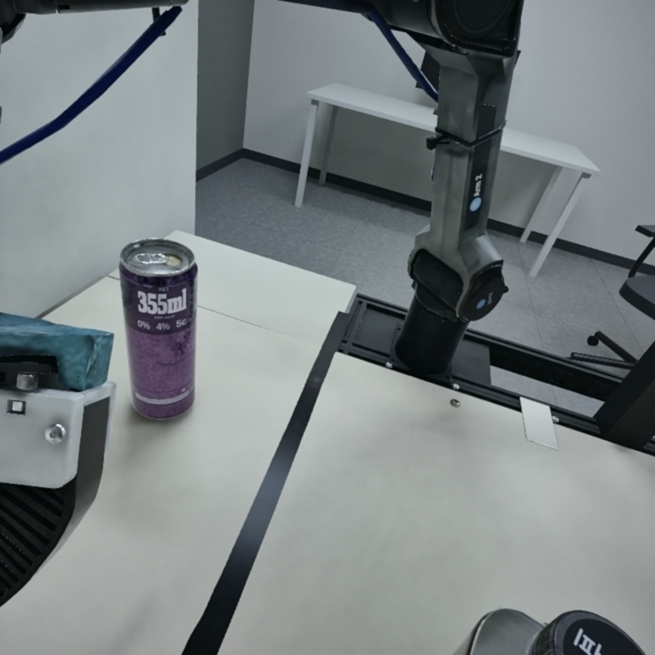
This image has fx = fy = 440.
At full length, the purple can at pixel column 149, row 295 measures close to 16.0 cm.
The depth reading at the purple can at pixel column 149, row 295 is 31.5 cm.
